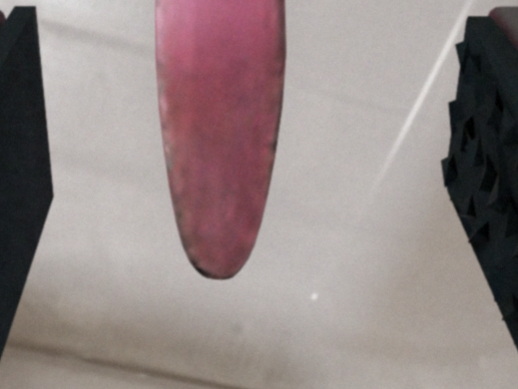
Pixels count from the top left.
Query: What is the depth gap between the gripper fingertips and the pink utensil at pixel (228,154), along the approach direction only?
Result: Approx. 5.2 cm.
Query: Could you work out how far sideways the hand must move to line up with the pink utensil?
Result: Left 0.1 cm.
Query: is the spot at pixel (166,11) on the gripper's right side
Return a boolean.
Result: False
Query: Could you estimate how far the spot at pixel (234,256) is from the fingertips of the gripper?
Result: Approx. 7.4 cm.
Query: Tell me how much farther the gripper must advance to line up with the spot at pixel (166,11).
Result: Approx. 5.2 cm.
